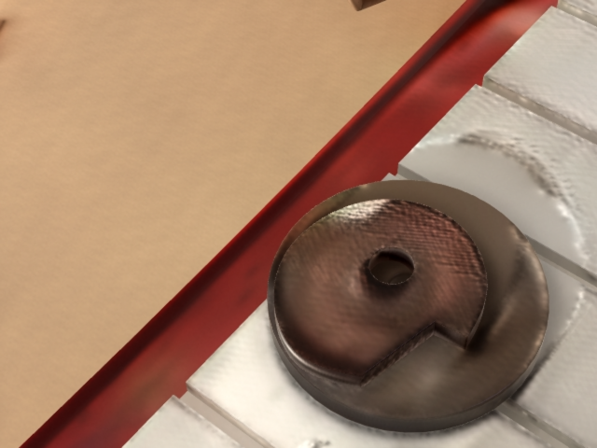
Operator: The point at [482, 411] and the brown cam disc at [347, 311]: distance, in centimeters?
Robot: 7.9 centimeters
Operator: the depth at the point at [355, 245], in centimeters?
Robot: 53.7 centimeters
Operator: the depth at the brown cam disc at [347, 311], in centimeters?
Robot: 51.3 centimeters
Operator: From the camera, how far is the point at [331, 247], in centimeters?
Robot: 53.7 centimeters
